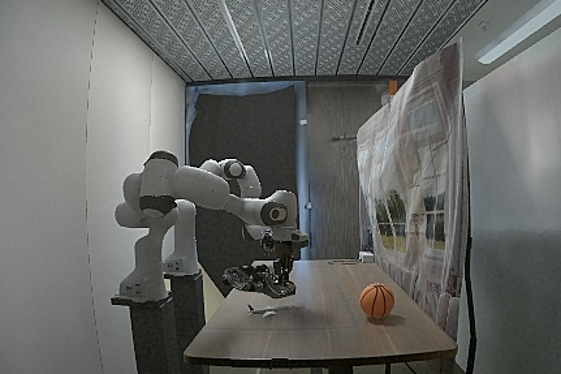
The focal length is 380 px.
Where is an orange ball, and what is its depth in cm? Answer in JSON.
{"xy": [376, 302], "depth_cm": 115.8}
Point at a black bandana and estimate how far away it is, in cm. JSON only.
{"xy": [250, 279], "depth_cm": 163.3}
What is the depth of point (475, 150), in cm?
227.2
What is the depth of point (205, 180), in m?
1.137
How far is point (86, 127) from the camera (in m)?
1.803
